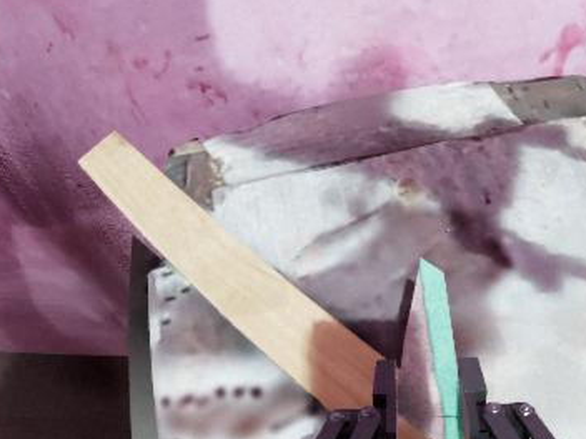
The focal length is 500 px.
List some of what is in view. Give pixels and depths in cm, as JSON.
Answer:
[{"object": "long wooden batten", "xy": [198, 253], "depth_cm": 28.4}]

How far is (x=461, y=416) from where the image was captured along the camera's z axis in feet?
0.51

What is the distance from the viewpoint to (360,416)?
147 mm

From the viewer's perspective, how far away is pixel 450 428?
15.3 centimetres

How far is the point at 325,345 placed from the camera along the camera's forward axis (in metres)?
0.24

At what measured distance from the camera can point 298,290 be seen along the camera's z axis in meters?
0.26

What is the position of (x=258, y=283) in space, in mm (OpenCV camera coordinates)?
(-19, 34, 267)

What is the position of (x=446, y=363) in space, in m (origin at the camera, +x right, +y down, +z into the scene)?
(0.056, 0.053, 0.170)

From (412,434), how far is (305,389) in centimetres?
5.7

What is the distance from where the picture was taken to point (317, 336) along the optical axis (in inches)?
9.62

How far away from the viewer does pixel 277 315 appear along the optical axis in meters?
0.26

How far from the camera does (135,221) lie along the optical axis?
305 mm
